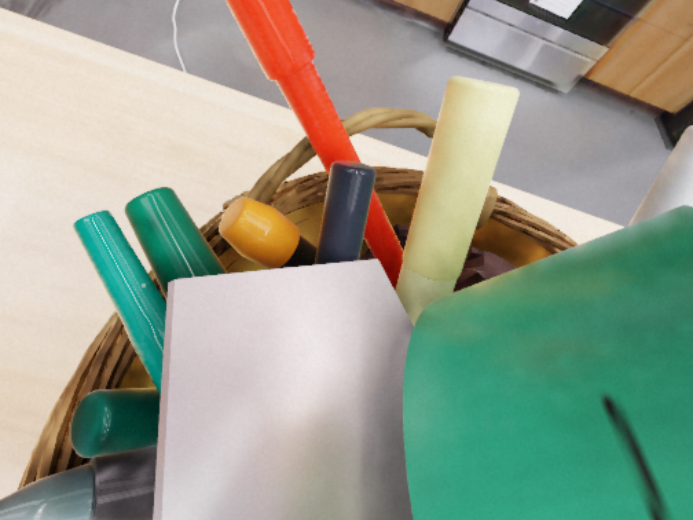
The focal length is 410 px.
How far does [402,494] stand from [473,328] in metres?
0.029

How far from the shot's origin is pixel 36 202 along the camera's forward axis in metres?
0.201

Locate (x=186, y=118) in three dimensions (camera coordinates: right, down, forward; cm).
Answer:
(-10.0, -8.9, 24.8)

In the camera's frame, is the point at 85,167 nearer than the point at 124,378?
No

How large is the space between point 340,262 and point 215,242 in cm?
3.1

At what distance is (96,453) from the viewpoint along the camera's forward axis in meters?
0.062

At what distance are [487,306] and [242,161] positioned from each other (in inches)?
8.20

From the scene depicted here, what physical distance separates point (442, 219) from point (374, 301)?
2.3 cm

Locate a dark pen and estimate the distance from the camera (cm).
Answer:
(344, 235), 7.8 cm

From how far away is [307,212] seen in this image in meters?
0.111

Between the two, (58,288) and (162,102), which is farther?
(162,102)

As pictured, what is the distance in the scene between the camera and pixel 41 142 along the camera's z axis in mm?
215

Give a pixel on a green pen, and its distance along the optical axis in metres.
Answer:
(99,423), 0.062 metres

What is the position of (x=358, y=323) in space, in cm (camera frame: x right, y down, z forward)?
(0.2, 1.1, 7.4)

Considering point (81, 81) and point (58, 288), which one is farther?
point (81, 81)

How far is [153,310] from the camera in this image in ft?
0.219

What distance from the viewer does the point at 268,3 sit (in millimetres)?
63

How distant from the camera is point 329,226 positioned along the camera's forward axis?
7.8cm

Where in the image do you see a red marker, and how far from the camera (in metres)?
(322, 116), 0.078 metres

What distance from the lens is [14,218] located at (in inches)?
7.70
